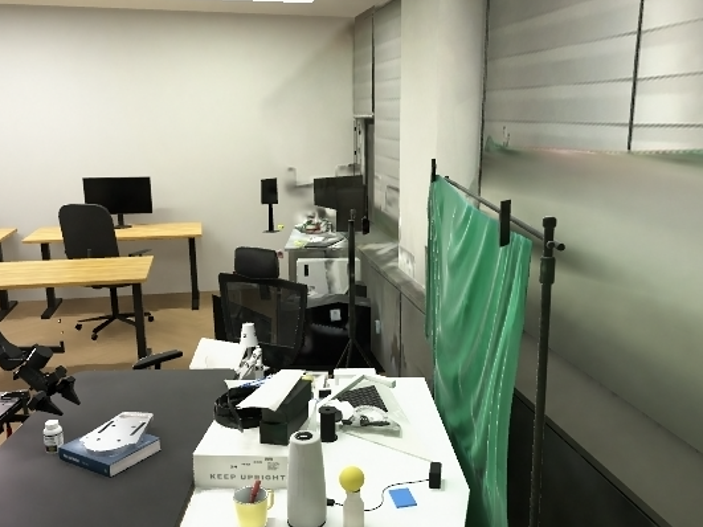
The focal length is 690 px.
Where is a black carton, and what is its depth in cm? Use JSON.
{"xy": [301, 395], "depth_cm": 222.2}
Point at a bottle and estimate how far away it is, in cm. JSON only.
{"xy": [355, 513], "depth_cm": 188.6}
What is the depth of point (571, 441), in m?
2.387
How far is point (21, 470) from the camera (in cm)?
216.7
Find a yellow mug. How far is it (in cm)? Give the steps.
Position in the image: (248, 514)
Edges: (235, 509), (270, 509)
Size in pixels = 270 − 235 = 35 px
Physical size ≈ 9.4 cm
Distance from the camera = focal length × physical size / size in pixels = 690 × 9.4 / 35 = 185.3 cm
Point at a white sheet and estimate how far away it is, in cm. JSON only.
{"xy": [282, 380], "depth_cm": 227.1}
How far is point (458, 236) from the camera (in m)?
2.458
